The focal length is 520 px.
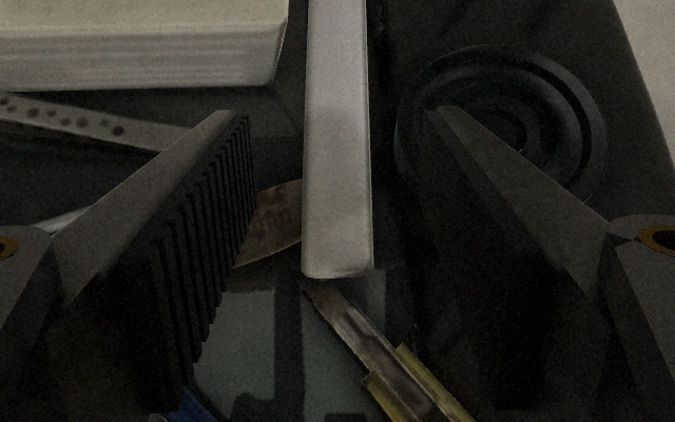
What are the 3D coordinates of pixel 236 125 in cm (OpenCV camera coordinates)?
(-1.9, -1.6, 9.9)

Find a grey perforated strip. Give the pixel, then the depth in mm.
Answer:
[150,134], 168 mm

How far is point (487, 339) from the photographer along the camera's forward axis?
6.0 centimetres

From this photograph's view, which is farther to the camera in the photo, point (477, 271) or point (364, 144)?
point (364, 144)

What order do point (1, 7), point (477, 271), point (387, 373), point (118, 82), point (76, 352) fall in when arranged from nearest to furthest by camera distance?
point (76, 352) < point (477, 271) < point (387, 373) < point (1, 7) < point (118, 82)

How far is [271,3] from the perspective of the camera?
0.154m

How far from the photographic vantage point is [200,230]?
0.070 metres

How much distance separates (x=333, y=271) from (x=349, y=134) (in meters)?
0.038

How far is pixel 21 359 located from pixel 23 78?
0.170m

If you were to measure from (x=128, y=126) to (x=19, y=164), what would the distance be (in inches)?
1.51

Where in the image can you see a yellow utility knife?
[387,367]

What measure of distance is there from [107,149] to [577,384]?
0.539ft

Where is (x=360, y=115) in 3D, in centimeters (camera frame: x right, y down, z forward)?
(0.6, -2.6, 14.3)

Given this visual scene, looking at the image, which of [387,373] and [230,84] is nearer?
[387,373]

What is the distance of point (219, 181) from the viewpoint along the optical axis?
0.265 feet

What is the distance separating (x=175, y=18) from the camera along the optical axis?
152 millimetres

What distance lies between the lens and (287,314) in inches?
5.91

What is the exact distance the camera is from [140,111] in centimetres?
17.8

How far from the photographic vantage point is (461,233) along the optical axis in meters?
0.073
